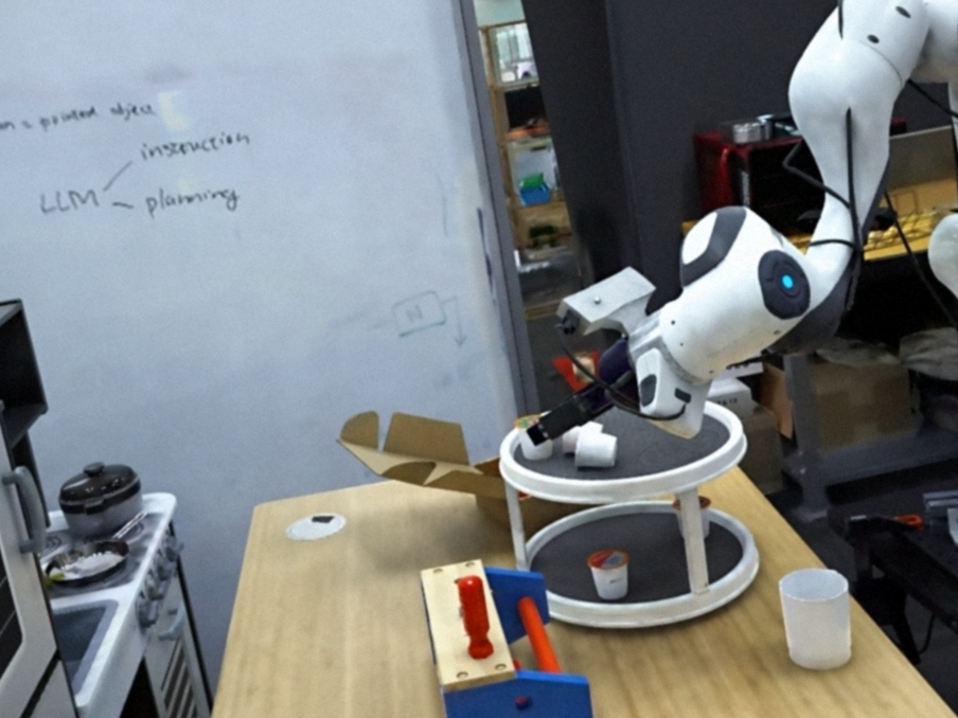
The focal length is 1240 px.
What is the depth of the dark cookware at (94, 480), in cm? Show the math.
Real size ≈ 11.2 cm
Edges: (60, 492), (132, 468)
Size in the image = sqrt((132 - 60)^2 + (492 - 468)^2) = 76 px
Depth = focal length * real size / size in the image = 1240 * 11.2 / 76 = 182.7 cm
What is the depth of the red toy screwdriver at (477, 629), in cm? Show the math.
Real size ≈ 8.2 cm
Edges: (468, 576), (482, 658)
Size in the image = sqrt((482 - 468)^2 + (658 - 576)^2) = 83 px
Depth = focal length * real size / size in the image = 1240 * 8.2 / 83 = 122.5 cm
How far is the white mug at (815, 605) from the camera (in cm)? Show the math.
Real size ≈ 10.6 cm
Edges: (811, 568), (822, 669)
Size in the image = sqrt((822 - 811)^2 + (669 - 568)^2) = 102 px
Depth = focal length * real size / size in the image = 1240 * 10.6 / 102 = 128.9 cm
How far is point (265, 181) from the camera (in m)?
2.371
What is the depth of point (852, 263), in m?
1.299
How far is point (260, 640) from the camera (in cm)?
155.5
